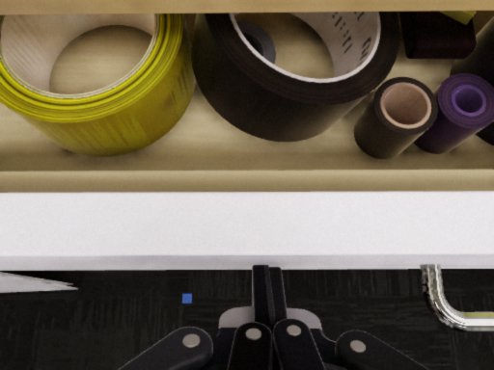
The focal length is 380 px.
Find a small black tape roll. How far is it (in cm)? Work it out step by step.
Location: (404, 115)
Opposite edges: (360, 150), (425, 85)
Size in the image = √((425 - 360)² + (150 - 85)²) = 92 px
Real size ≈ 4.8 cm
Distance = focal length · real size / size in the image = 380 · 4.8 / 92 = 19.8 cm
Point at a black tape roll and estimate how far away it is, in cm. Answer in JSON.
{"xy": [241, 101], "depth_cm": 18.5}
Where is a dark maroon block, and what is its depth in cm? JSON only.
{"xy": [448, 41], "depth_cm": 20.1}
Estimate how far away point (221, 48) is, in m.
0.166
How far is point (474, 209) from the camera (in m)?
0.109
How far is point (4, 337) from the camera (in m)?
0.877
